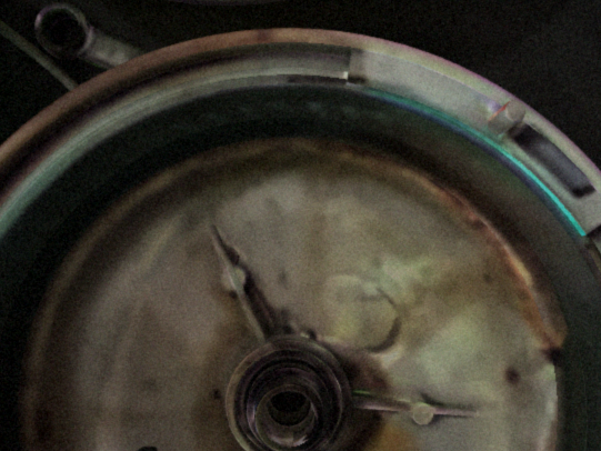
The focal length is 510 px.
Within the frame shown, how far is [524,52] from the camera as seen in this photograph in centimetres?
19.0

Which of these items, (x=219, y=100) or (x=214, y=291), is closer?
(x=219, y=100)

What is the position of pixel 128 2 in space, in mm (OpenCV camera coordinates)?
(-62, -80, 187)

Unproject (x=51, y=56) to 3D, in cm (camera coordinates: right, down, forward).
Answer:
(-8.9, -6.0, 18.4)

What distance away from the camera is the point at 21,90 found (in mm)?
182

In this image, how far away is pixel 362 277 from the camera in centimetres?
16.7

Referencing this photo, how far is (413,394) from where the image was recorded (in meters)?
0.163

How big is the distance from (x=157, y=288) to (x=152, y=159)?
0.041m

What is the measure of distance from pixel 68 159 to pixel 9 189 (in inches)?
0.65

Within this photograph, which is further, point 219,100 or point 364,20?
point 364,20

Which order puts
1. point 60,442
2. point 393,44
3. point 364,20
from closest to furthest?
1. point 393,44
2. point 60,442
3. point 364,20

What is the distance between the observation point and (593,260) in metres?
0.128

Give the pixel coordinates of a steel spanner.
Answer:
[98,54]

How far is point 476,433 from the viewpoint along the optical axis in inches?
6.24

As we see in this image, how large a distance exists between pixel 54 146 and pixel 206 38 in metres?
0.046

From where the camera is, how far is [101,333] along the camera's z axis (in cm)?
15.8

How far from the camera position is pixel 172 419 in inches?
6.28

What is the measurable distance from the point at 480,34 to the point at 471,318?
0.335ft

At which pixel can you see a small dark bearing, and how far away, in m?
(299, 441), 0.132 m
